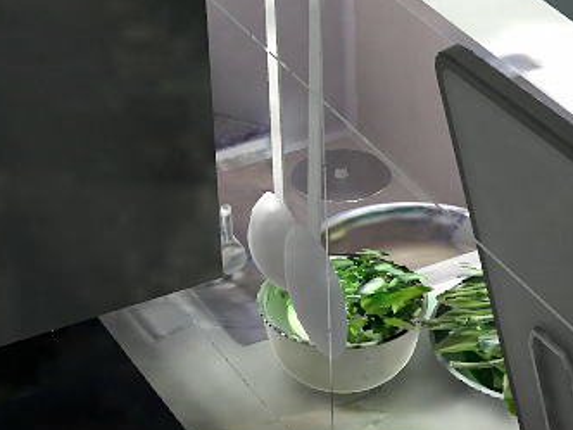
Q: I'd like the distance from the camera to the surface at (325, 88).
Options: 3.83 metres | 2.44 metres
A: 2.44 metres
Q: farther from camera: the surface at (21, 239) or the surface at (542, 168)?
Options: the surface at (542, 168) | the surface at (21, 239)
A: the surface at (21, 239)
Q: Would you say the surface at (100, 332) is behind the surface at (389, 37), depth-wise, from the camera's view?
Options: Yes | No
A: Yes
Q: Estimate the distance between the camera and the surface at (180, 159).
Options: 2.34 metres | 1.53 metres
A: 1.53 metres
